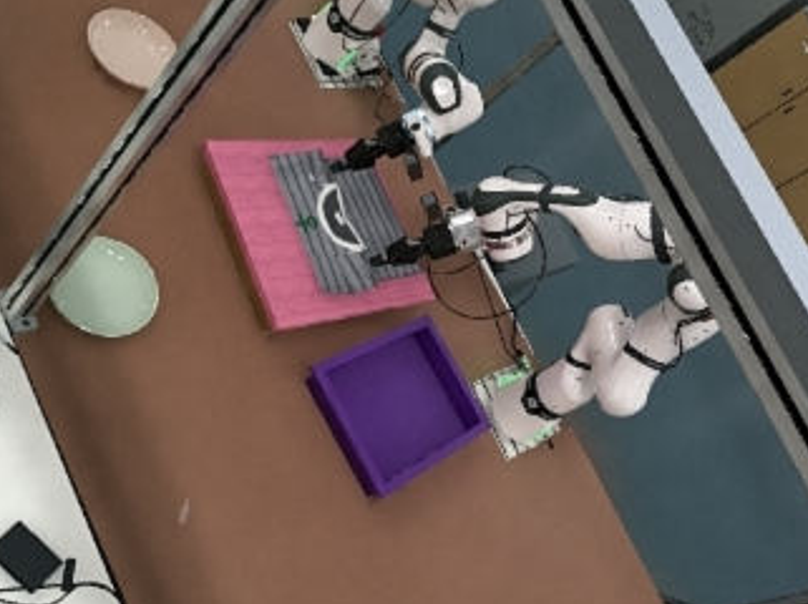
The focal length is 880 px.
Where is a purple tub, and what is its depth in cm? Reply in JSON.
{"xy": [393, 426], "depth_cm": 188.7}
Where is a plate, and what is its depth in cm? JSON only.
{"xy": [137, 36], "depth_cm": 190.7}
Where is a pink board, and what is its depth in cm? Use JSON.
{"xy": [230, 177], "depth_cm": 179.3}
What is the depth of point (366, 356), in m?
1.922
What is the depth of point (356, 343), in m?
1.928
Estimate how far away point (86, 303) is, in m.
1.562
